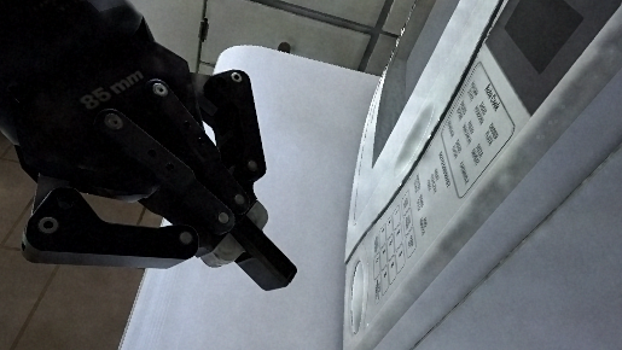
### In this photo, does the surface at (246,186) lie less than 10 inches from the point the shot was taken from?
yes

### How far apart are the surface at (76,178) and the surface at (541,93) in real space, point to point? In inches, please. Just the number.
7.1

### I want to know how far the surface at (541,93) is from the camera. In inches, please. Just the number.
6.4

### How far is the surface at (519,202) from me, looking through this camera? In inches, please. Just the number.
6.9

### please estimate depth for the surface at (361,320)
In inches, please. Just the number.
11.2

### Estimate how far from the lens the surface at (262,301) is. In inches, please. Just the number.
13.4

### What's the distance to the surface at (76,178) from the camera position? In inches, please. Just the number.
5.7

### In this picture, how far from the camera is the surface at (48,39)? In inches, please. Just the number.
5.2

